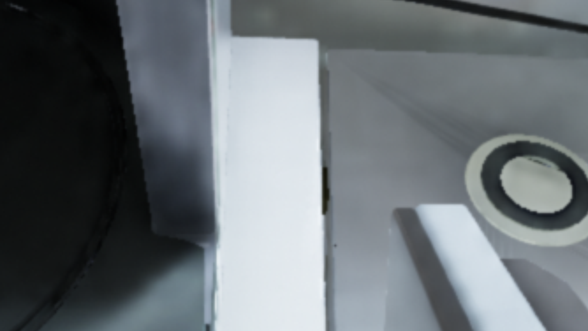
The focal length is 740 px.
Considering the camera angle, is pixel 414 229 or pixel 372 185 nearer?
pixel 414 229

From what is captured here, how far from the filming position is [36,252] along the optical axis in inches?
7.34

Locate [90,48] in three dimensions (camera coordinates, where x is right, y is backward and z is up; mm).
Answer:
(-65, -232, 37)

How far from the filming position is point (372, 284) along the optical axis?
1.275 ft

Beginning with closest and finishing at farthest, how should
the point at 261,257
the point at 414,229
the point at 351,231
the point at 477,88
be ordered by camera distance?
the point at 414,229, the point at 261,257, the point at 351,231, the point at 477,88

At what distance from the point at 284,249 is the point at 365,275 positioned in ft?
0.504

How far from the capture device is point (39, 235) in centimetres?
19.0

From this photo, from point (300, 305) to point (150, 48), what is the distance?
11.9 cm

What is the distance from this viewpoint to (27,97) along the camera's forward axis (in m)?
0.217

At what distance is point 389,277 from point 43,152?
156 millimetres

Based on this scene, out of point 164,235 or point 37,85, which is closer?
point 164,235

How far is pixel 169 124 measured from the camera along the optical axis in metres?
0.158

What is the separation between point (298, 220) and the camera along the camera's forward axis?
0.253 meters

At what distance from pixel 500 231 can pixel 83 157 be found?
0.272 metres

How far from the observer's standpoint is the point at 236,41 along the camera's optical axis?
0.997 ft

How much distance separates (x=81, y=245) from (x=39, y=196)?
0.82 inches

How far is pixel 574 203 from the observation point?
424mm

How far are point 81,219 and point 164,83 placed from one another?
0.062m

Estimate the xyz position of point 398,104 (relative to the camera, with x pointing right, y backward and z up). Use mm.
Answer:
(65, -465, 38)

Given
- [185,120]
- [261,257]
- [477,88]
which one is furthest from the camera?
[477,88]

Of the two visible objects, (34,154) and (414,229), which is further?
(34,154)

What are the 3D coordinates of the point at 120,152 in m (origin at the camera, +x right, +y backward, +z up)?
(-0.049, -0.208, 0.004)

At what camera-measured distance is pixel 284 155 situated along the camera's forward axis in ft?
0.884
